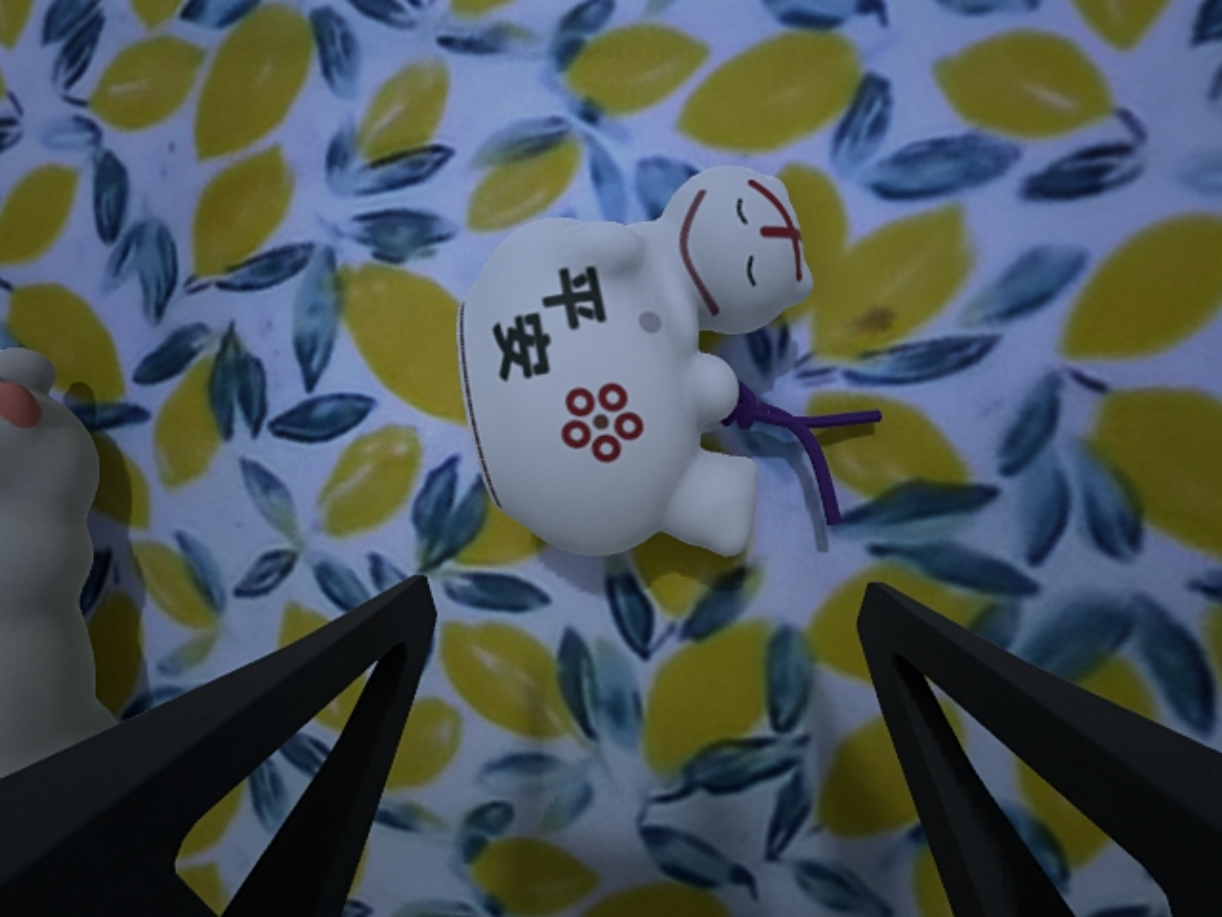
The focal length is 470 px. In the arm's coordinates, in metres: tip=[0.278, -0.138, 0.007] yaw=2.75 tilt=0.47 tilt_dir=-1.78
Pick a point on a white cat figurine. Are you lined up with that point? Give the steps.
White cat figurine: at (585, 383)
Where the gripper would land: (657, 538)
Offset right in the image: about -0.016 m
Offset up in the image: about 0.052 m
Image right, in the arm's axes = (cos(yaw), sin(yaw)) = (cos(2.75), sin(2.75)) = (-0.924, 0.382)
Image up, in the arm's axes = (-sin(yaw), cos(yaw)) = (-0.382, -0.924)
Move = offset right * image right + offset up * image up = -0.016 * (-0.924, 0.382) + 0.052 * (-0.382, -0.924) = (-0.005, -0.054) m
Goal = tip + move = (0.278, -0.138) + (-0.005, -0.054) = (0.273, -0.192) m
Distance to move = sqrt((-0.005)^2 + (-0.054)^2) = 0.054 m
Lined up (within 0.02 m)? 0.054 >= 0.02, so no
